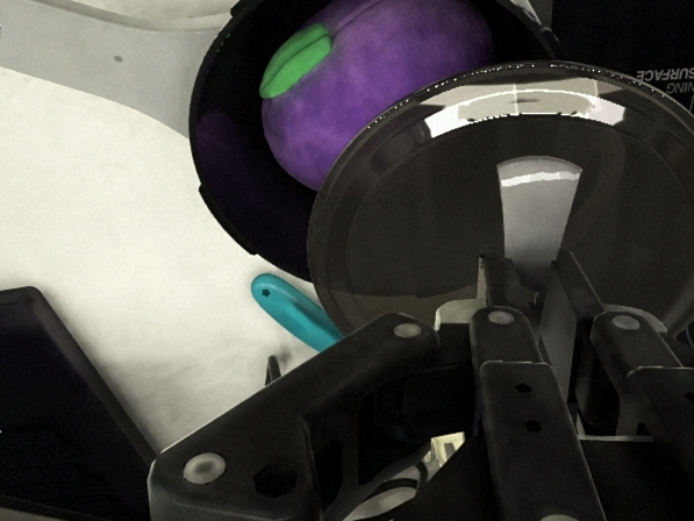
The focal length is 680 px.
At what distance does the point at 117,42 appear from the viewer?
0.623 ft

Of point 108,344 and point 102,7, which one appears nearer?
point 102,7

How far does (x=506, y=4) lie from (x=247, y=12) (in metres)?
0.07

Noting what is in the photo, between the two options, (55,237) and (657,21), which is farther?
(55,237)

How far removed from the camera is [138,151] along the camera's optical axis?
29.9 cm

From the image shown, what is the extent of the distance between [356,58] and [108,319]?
0.23m

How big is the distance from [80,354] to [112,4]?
204 millimetres

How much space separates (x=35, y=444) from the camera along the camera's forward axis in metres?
0.42

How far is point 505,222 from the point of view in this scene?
0.16 meters

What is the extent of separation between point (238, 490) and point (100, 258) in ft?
0.91

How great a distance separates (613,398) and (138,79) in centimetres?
15.2

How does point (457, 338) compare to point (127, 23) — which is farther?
point (127, 23)

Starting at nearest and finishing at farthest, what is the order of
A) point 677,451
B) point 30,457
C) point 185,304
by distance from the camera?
point 677,451 → point 185,304 → point 30,457

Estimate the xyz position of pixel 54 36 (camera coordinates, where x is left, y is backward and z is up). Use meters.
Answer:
(0.081, -0.190, 0.062)

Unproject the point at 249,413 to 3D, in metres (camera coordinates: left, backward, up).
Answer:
(0.014, -0.102, -0.023)

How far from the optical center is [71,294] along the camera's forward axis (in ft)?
1.18

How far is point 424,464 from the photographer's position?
0.42 meters

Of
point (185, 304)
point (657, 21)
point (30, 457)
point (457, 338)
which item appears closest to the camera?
point (457, 338)

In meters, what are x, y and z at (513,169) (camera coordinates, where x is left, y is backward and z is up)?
(-0.038, -0.153, 0.021)

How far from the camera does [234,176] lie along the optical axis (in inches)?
9.02

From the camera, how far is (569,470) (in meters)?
0.08

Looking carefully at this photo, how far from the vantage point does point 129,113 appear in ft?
0.94

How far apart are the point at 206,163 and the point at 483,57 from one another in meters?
0.10
